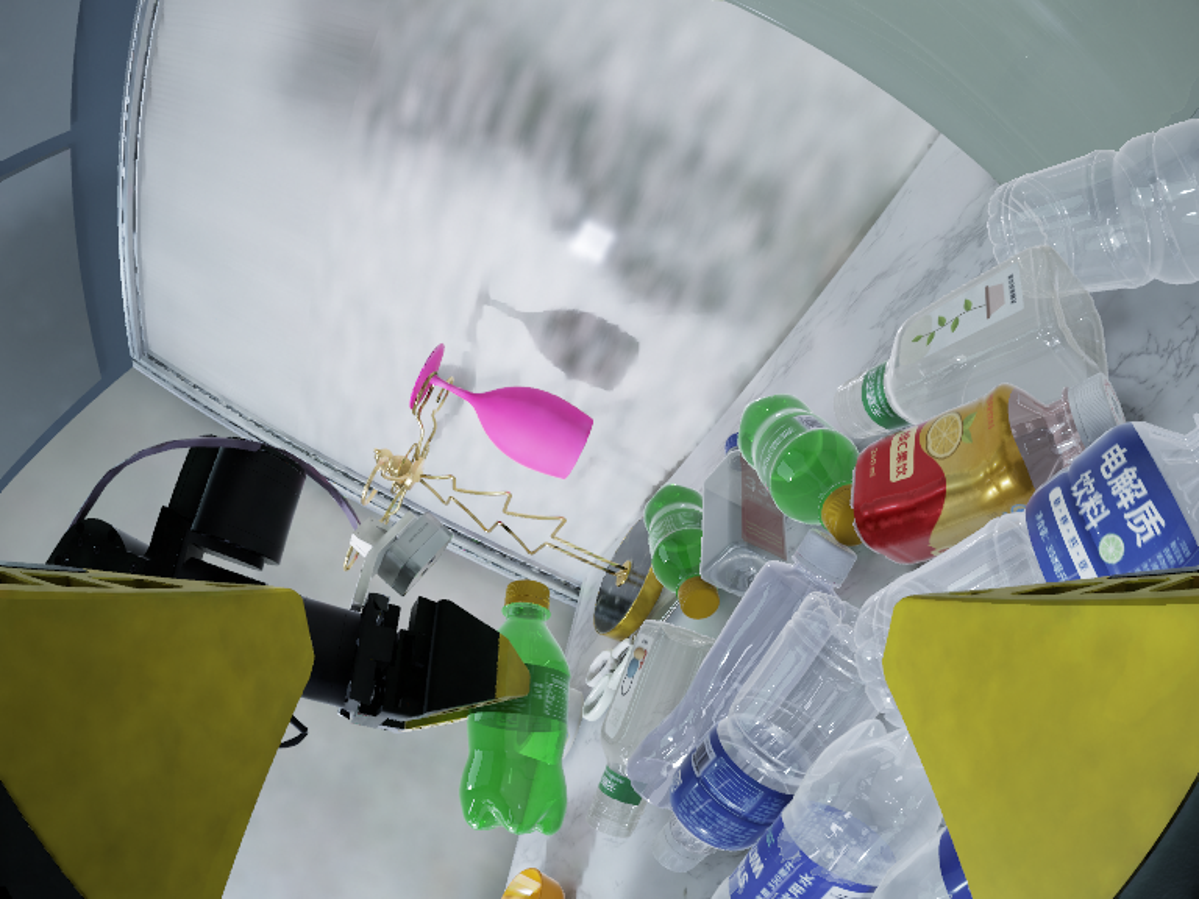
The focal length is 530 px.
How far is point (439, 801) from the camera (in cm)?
56.7
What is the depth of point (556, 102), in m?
0.43
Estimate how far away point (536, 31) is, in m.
0.39
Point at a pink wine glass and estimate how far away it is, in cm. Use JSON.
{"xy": [525, 423], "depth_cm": 48.4}
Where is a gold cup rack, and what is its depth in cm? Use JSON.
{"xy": [628, 587], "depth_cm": 56.5}
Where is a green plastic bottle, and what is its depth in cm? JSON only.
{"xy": [509, 756], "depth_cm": 25.0}
